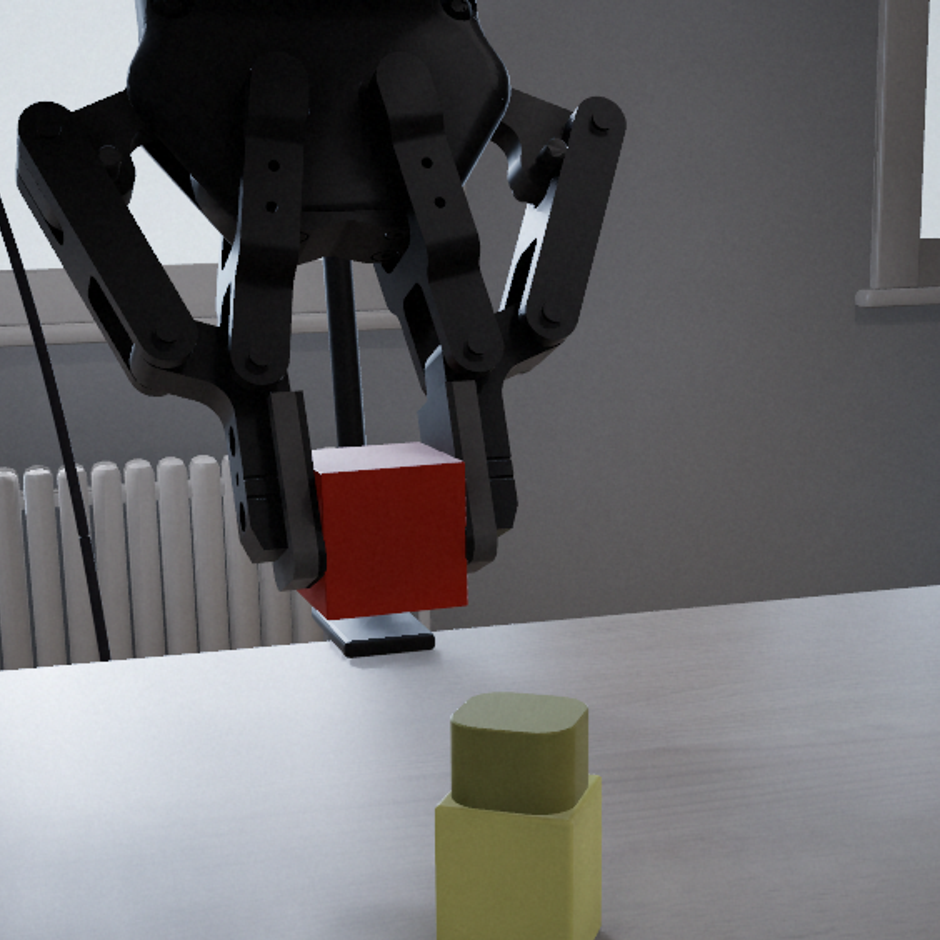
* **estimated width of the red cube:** 2.9 centimeters.
